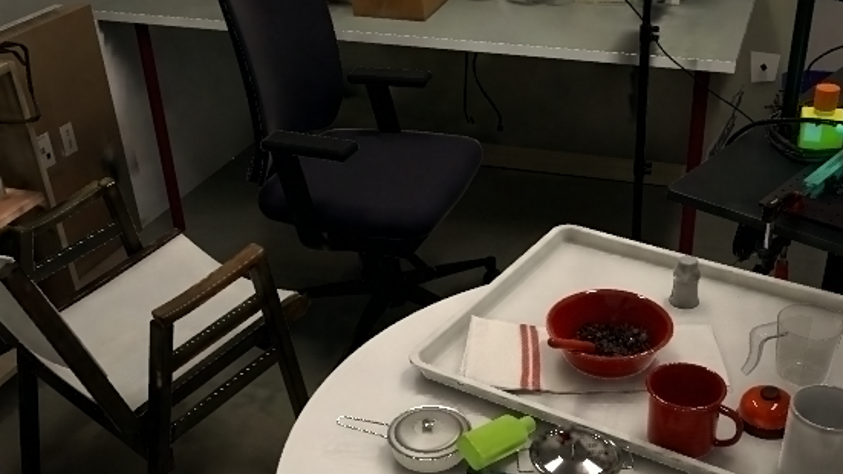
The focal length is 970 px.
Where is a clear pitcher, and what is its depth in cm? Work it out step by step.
Position in the image: (813, 334)
Edges: (749, 332), (835, 353)
Size in the image = √((835 − 749)² + (353 − 332)²) = 89 px
True size ≈ 10.5 cm
Depth = focal length × true size ÷ size in the image = 970 × 10.5 ÷ 89 = 114.4 cm
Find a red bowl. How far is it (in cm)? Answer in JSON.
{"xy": [579, 311], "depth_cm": 132.6}
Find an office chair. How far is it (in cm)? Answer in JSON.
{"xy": [271, 34], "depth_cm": 236.6}
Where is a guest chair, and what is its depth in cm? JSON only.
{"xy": [129, 372], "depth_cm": 194.3}
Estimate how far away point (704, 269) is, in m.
1.461
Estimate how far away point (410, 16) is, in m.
2.682
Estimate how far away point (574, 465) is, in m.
1.067
